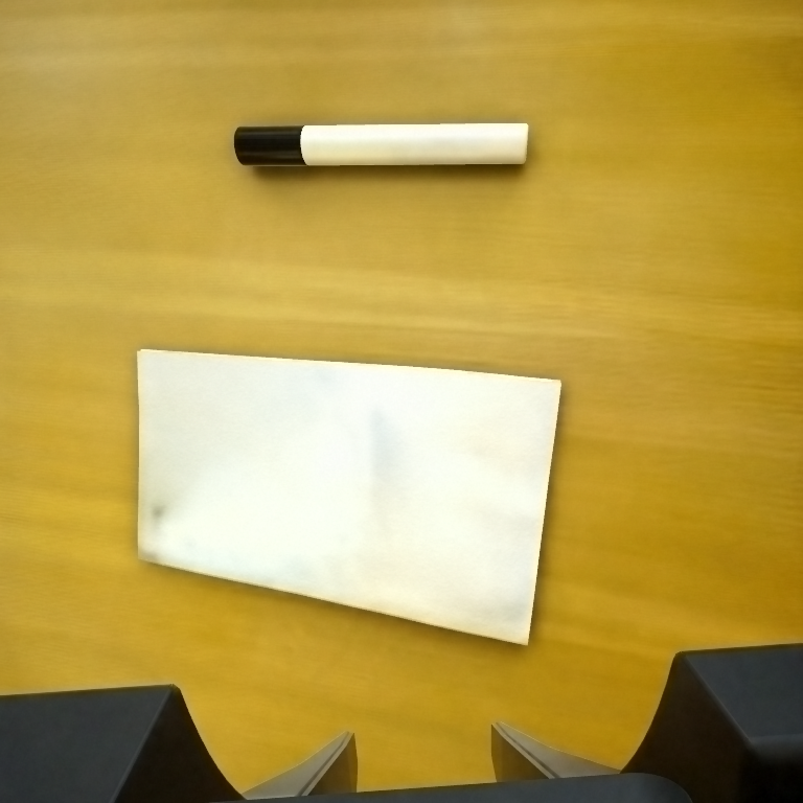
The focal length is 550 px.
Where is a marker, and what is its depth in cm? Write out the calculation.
Location: (459, 146)
Edge pixels: (301, 145), (526, 143)
Apparent size = sqrt((526 - 301)^2 + (145 - 143)^2) = 225 px
Real size ≈ 10.6 cm
Distance = focal length * real size / apparent size = 550 * 10.6 / 225 = 25.9 cm
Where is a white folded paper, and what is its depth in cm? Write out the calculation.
Location: (411, 520)
Edge pixels: (139, 462), (544, 512)
Apparent size = sqrt((544 - 139)^2 + (512 - 462)^2) = 408 px
Real size ≈ 20.1 cm
Distance = focal length * real size / apparent size = 550 * 20.1 / 408 = 27.1 cm
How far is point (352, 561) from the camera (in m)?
0.253
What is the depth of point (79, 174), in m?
0.309
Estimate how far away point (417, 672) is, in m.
0.252
